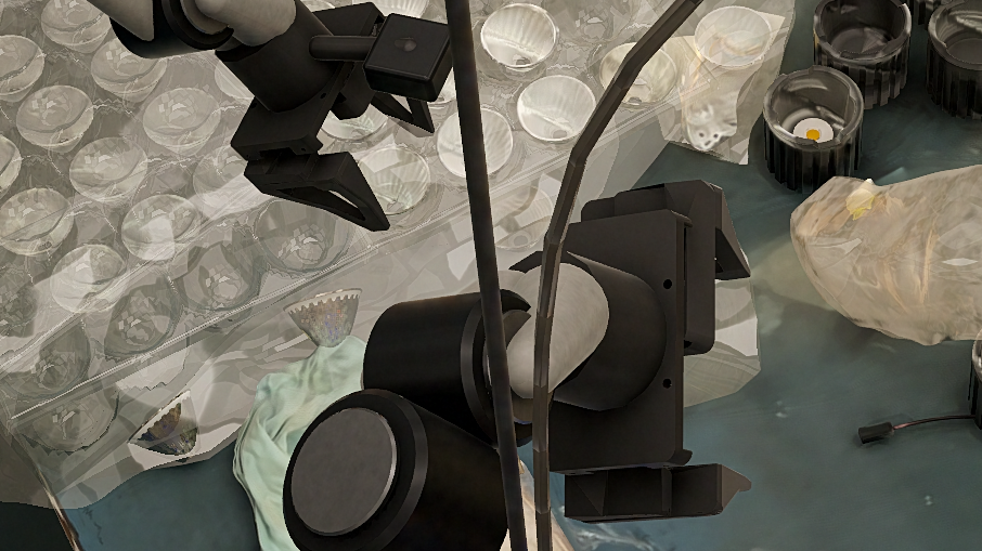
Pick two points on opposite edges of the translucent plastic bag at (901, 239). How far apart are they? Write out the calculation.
True size ≈ 9.2 cm
Edge pixels: (896, 183), (910, 339)
Size in the image = √((910 - 896)² + (339 - 183)²) = 157 px
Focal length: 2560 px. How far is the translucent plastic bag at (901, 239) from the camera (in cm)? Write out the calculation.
Depth = focal length · true size / size in the image = 2560 · 9.2 / 157 = 150.0 cm
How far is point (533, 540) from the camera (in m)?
1.471
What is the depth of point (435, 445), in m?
0.878
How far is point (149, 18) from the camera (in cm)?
137.4
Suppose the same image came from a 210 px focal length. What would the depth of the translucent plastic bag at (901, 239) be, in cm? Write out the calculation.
Depth = focal length · true size / size in the image = 210 · 9.2 / 157 = 12.3 cm
